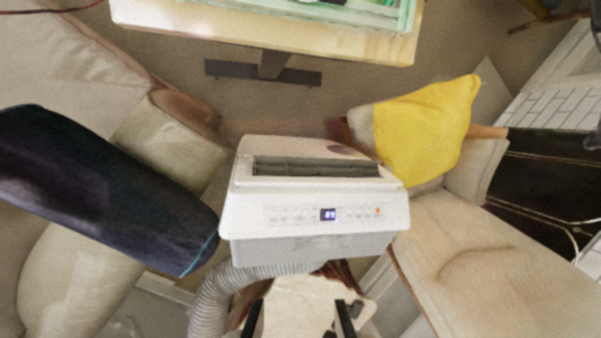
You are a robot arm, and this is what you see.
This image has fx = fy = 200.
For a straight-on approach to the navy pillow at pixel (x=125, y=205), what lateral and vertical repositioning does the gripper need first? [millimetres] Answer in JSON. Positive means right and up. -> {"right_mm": -323, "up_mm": 35}
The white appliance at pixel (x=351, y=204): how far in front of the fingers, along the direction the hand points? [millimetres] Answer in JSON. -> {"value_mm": 342}
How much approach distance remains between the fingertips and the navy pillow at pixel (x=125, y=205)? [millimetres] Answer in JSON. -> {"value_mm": 221}
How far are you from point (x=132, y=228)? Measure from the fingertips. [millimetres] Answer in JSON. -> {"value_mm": 384}
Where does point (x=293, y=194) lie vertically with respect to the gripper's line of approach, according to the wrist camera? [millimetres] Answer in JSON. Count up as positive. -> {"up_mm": 41}
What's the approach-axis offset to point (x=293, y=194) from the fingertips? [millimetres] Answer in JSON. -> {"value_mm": 307}
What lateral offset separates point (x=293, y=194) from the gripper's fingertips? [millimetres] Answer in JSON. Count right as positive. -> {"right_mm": -15}
